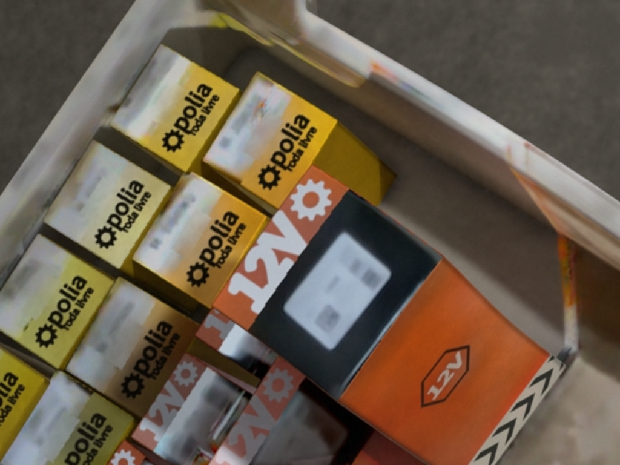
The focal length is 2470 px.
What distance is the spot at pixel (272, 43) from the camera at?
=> about 1.271m
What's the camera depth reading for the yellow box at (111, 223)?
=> about 1.220m
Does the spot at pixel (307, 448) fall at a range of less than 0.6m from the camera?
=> no
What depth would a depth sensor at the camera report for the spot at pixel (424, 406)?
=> about 1.101m
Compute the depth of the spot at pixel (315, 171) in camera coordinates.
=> about 1.077m
